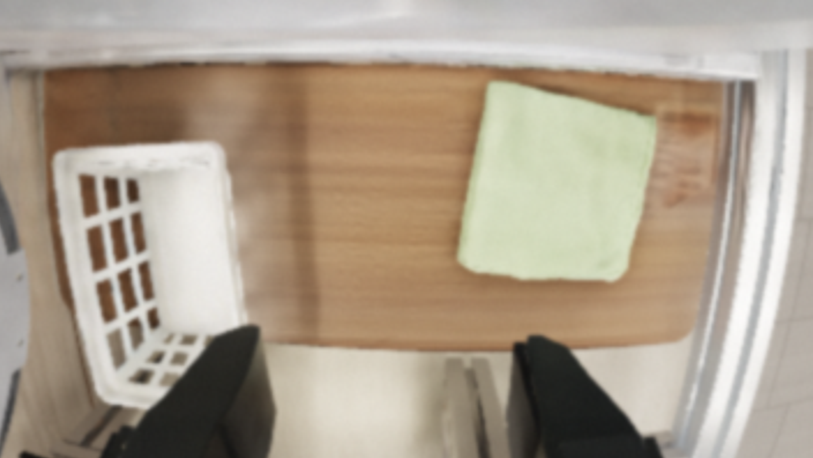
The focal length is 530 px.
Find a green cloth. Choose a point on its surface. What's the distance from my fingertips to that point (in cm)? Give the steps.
Where the fingertips would meet: pixel (384, 353), depth ≈ 11.3 cm
Green cloth: pixel (567, 163), depth ≈ 29.5 cm
Ahead = object depth − fingertip depth = 29.5 − 11.3 = 18.2 cm
Right of the fingertips ≈ 9.4 cm
Down from the fingertips ≈ -4.0 cm
Distance = √(ahead² + right² + down²) = √(18.2² + 9.4² + (-4.0)²) = 20.9 cm
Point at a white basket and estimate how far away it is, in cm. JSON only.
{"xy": [176, 234], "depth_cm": 30.7}
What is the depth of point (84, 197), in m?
0.306
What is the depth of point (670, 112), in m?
0.297
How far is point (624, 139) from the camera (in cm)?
29.2
